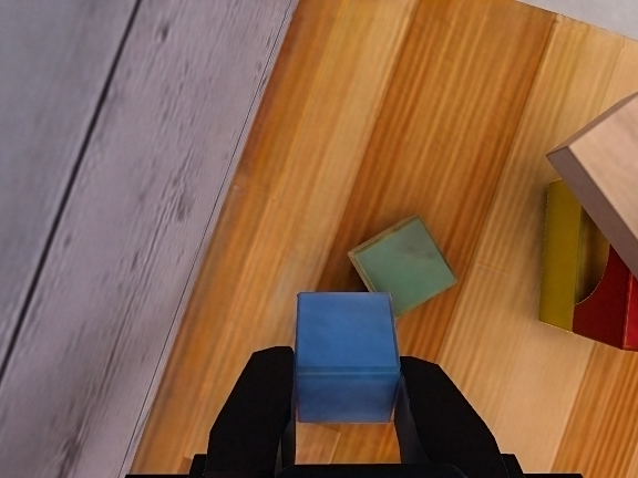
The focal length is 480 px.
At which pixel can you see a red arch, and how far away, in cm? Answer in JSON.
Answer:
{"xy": [635, 330], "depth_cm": 14.5}

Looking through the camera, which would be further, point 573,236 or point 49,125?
point 573,236

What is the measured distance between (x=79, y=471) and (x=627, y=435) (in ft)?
0.699

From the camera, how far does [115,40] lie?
83 millimetres

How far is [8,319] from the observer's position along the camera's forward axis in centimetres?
8.0

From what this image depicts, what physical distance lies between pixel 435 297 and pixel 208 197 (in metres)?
0.104

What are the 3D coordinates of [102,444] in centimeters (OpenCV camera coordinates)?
(-7.0, 6.7, 15.5)

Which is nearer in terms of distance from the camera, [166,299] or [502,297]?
[166,299]

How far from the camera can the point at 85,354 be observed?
0.117 m

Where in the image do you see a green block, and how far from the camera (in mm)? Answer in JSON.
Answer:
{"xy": [404, 247], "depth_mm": 176}

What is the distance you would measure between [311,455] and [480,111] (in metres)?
0.165

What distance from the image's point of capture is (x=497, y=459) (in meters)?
0.098

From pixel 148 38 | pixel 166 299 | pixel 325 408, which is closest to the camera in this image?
pixel 148 38

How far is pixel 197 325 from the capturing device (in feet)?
0.674

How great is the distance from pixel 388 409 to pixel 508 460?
44mm

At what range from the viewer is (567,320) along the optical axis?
0.180 metres

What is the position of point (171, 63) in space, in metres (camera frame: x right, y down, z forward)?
(-0.033, -0.039, 0.107)

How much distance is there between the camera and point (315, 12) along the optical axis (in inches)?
8.17

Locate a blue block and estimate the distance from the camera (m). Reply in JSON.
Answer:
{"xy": [337, 338], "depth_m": 0.137}

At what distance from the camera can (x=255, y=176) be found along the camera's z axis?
0.206 metres
